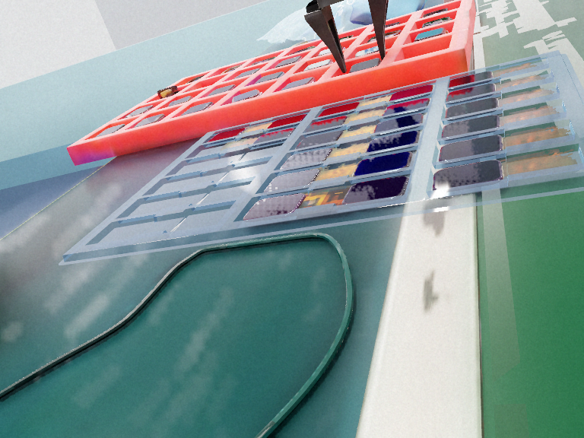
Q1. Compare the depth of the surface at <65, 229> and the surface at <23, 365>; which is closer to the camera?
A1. the surface at <23, 365>

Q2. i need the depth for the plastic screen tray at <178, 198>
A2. approximately 48 cm

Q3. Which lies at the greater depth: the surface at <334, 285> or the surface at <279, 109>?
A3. the surface at <279, 109>

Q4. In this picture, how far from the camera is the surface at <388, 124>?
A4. approximately 47 cm

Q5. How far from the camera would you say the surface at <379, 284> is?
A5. approximately 27 cm

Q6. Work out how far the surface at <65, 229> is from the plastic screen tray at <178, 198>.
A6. approximately 12 cm

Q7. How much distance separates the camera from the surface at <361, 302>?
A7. approximately 26 cm

